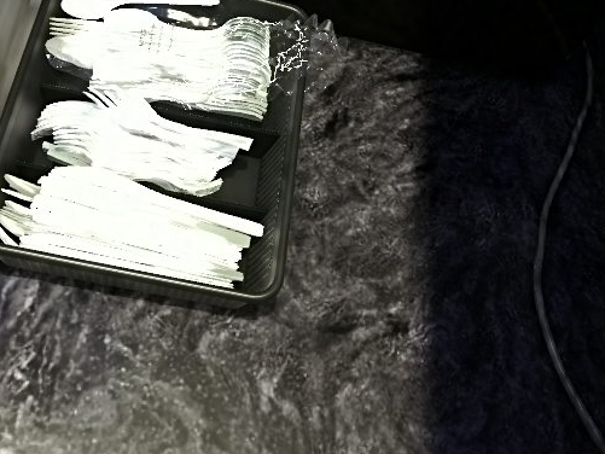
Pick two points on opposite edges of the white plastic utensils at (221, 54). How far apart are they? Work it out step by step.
Real size ≈ 23.5 cm
Endpoints: (83, 32), (341, 74)
Apparent size = sqrt((341 - 83)^2 + (74 - 32)^2) = 261 px
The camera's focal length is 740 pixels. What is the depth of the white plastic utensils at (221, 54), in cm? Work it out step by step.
Distance = focal length * real size / apparent size = 740 * 23.5 / 261 = 66.6 cm
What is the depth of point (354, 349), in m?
0.641
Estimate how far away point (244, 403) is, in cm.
59.9
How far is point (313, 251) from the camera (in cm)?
67.5
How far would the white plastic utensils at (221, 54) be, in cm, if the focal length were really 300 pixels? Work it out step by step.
Distance = focal length * real size / apparent size = 300 * 23.5 / 261 = 27.0 cm
